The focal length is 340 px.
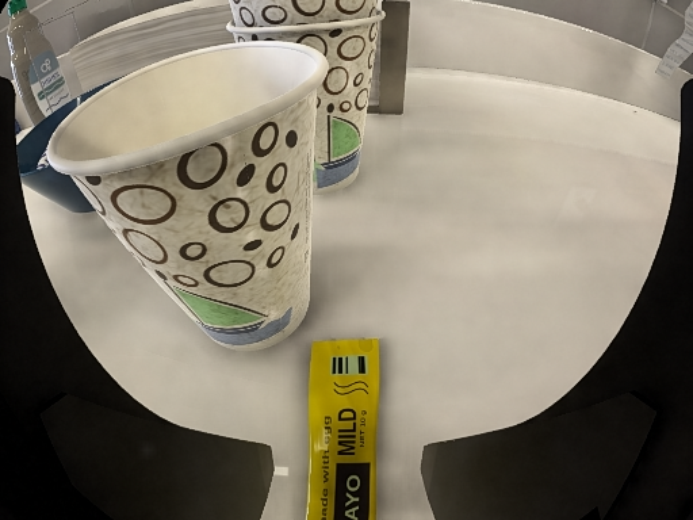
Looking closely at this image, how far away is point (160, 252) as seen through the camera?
85 mm

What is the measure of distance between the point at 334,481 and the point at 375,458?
0.061 feet

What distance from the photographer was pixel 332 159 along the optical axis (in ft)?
0.660

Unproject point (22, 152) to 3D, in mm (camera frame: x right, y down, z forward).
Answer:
(-291, -96, 198)

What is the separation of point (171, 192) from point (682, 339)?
3.43 inches

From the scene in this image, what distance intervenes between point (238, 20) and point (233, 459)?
186 millimetres

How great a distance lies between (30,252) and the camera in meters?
0.022

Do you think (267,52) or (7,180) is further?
(267,52)

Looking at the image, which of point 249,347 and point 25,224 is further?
point 249,347

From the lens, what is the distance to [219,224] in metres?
0.082

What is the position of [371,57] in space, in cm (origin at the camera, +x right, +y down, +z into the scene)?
(1.4, -11.1, 16.5)

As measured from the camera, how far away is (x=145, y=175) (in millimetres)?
62

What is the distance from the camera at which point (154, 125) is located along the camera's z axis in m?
0.119

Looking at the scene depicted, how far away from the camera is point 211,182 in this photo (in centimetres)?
7.1

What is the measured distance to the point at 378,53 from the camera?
0.855 feet

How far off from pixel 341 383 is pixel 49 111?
0.539 m

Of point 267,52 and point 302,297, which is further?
point 302,297
